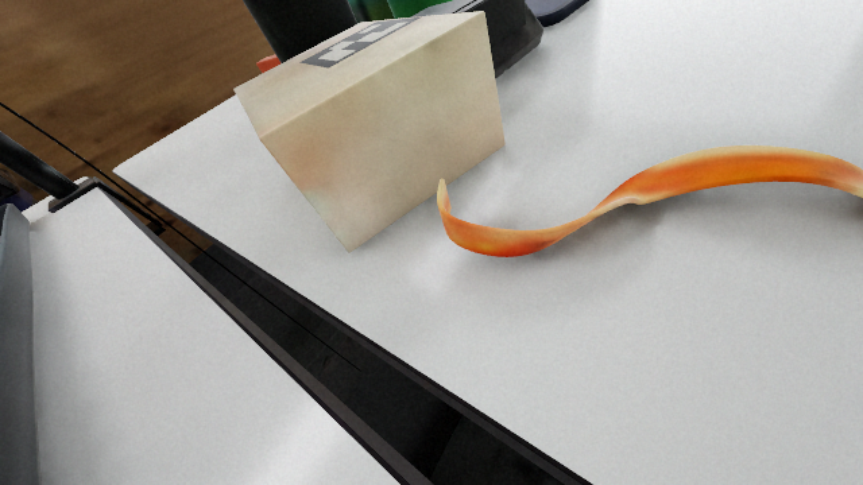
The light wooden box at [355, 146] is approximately 9.7 centimetres in width.
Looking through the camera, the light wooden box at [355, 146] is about 11.5 centimetres away.
